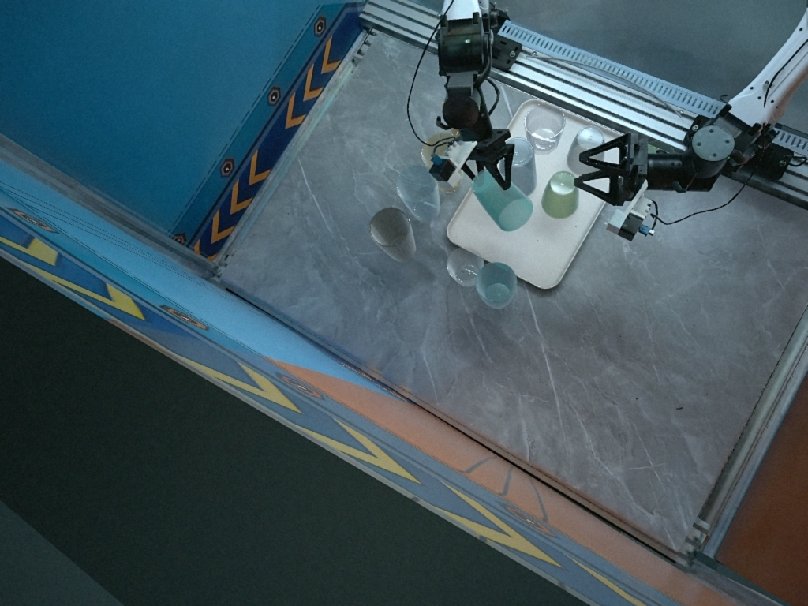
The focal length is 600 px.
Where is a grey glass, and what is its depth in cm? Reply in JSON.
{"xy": [383, 226], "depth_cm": 125.5}
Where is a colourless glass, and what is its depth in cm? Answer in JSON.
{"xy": [542, 128], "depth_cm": 131.2}
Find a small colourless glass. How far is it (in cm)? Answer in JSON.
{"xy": [461, 271], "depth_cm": 127.5}
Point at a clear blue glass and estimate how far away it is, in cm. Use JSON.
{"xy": [420, 182], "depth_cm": 127.5}
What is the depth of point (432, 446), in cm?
56.1
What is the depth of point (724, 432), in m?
1.121
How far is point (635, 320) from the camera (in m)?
1.196
